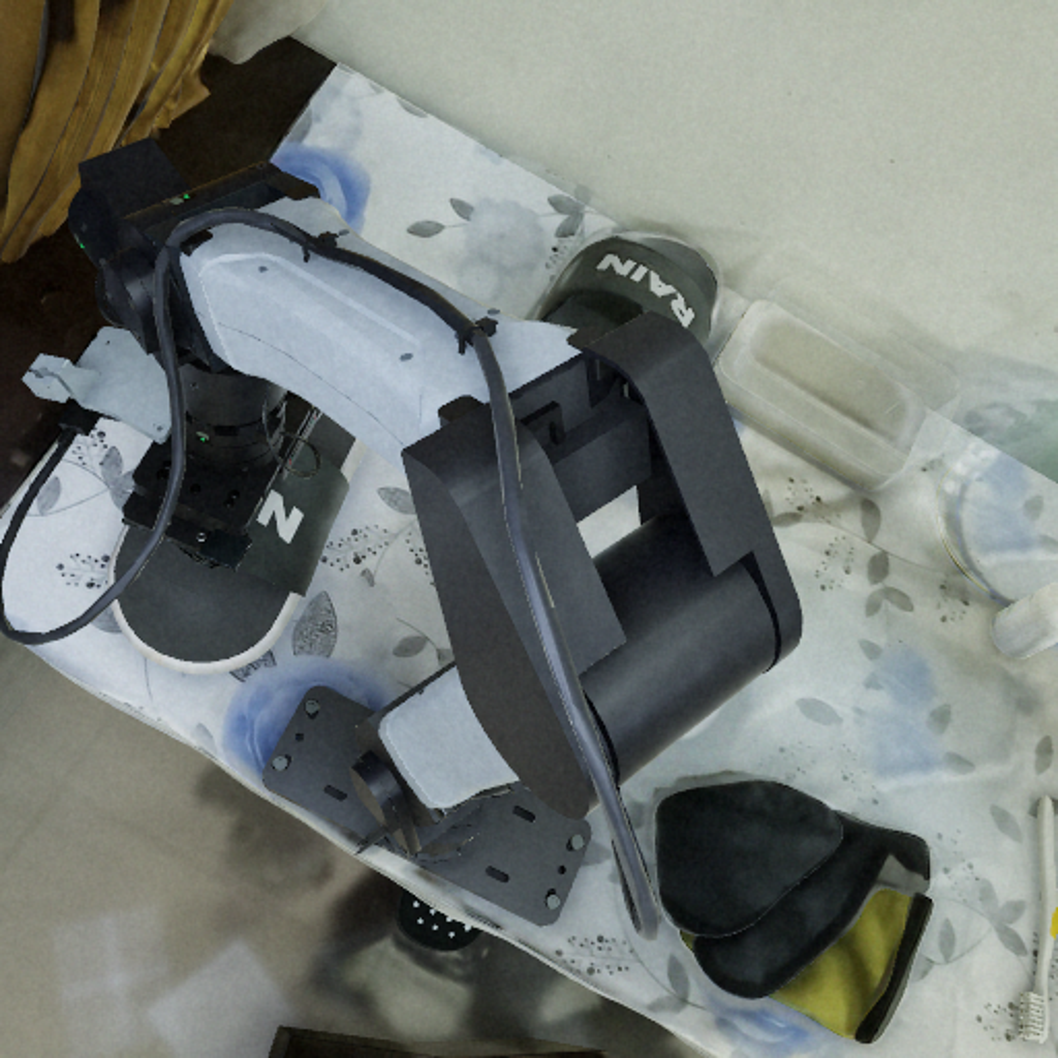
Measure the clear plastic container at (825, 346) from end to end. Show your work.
Real span: about 18.0 cm
Edges: (737, 322), (940, 449)
Apparent span = sqrt((940 - 737)^2 + (449 - 322)^2) = 239 px
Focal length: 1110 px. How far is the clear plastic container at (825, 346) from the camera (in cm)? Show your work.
Distance from the camera = focal length * real span / apparent span = 1110 * 18.0 / 239 = 83.6 cm
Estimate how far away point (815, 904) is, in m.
0.712
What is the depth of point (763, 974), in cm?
69.0
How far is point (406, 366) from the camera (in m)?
0.333
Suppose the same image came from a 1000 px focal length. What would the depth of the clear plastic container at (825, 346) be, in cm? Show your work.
Distance from the camera = focal length * real span / apparent span = 1000 * 18.0 / 239 = 75.3 cm
